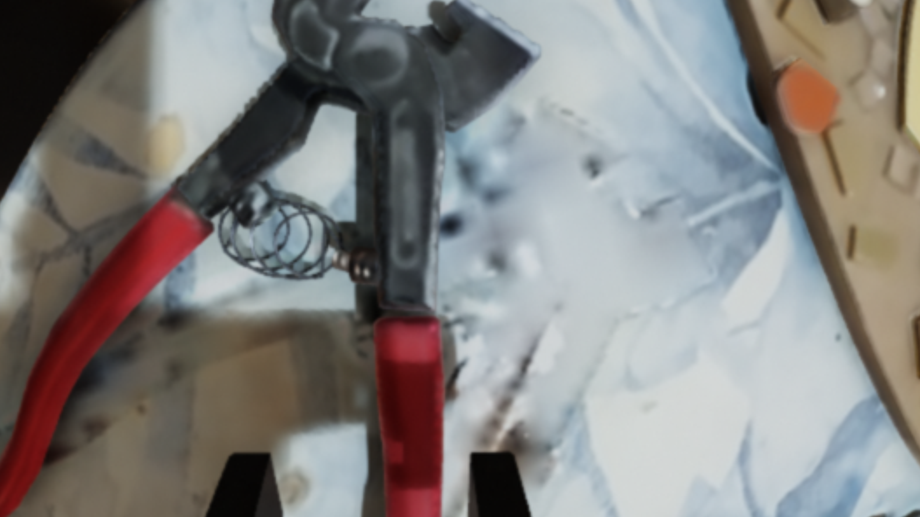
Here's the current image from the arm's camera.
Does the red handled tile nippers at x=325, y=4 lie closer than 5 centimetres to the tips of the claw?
No

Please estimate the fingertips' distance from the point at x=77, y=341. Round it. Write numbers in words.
Nine centimetres

